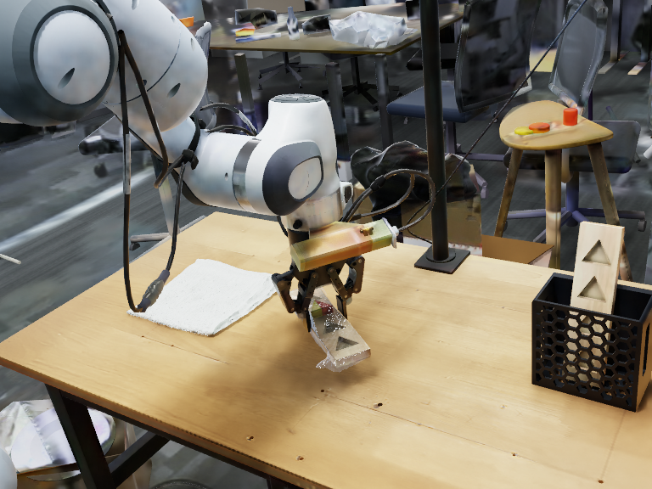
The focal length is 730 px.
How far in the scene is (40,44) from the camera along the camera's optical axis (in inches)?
20.07

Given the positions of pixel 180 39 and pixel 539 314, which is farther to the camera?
pixel 539 314

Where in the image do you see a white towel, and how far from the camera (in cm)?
[210,309], 127.3 cm

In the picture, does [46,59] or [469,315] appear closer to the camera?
[46,59]

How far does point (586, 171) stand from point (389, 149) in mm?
1366

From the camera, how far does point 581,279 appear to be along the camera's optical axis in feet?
3.113

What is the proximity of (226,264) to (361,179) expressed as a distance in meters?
0.488

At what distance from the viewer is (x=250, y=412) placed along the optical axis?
1.020 metres

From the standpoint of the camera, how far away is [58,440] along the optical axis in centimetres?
202.7

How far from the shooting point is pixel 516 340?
109.3 centimetres

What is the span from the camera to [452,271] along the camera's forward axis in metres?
1.289

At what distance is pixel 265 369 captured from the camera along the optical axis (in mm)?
1105

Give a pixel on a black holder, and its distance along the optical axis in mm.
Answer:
(637,359), 889 mm

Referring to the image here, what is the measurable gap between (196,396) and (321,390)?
18.4 cm

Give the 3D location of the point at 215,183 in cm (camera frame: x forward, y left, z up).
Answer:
(91.0, 13.8, 7.5)

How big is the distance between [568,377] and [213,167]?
543 millimetres

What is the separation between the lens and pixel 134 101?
2.256ft

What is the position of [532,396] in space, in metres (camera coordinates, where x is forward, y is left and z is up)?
(0.977, -0.276, -0.202)

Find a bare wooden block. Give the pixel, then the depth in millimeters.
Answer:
[595, 257], 942 millimeters

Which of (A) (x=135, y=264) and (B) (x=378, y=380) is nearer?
(B) (x=378, y=380)
